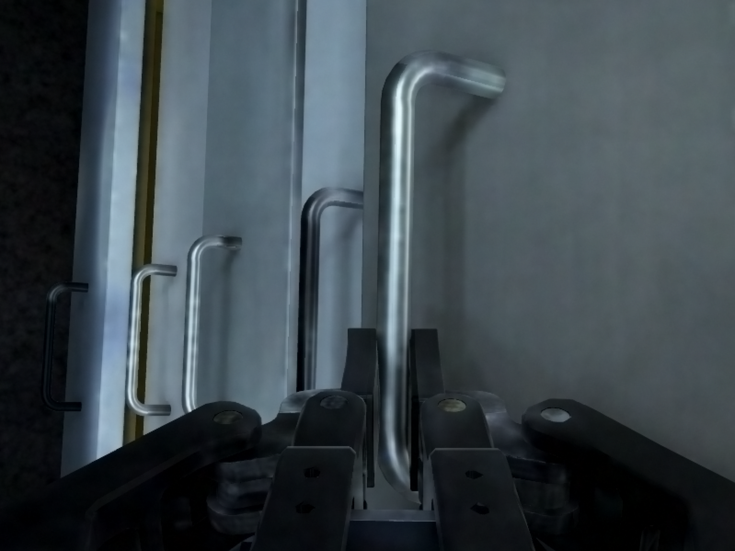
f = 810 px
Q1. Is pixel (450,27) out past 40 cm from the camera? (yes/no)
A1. No

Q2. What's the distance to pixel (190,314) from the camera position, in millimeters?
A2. It's about 454 mm away.

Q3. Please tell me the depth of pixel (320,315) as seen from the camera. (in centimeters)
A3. It's about 38.6 cm away.

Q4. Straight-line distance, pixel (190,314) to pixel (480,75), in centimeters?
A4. 29.0 cm or so.

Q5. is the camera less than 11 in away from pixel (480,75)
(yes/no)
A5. Yes

